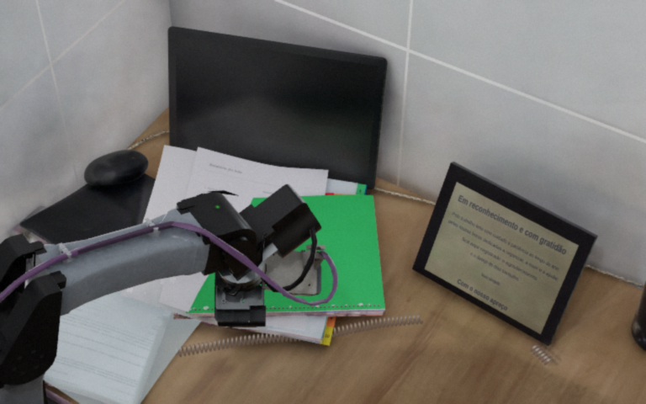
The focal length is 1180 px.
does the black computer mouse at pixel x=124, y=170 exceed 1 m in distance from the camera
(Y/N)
Y
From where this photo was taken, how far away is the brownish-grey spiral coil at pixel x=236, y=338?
around 1.67 m
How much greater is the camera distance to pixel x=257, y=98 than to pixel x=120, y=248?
around 0.60 m
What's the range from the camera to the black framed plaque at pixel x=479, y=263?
around 1.71 m
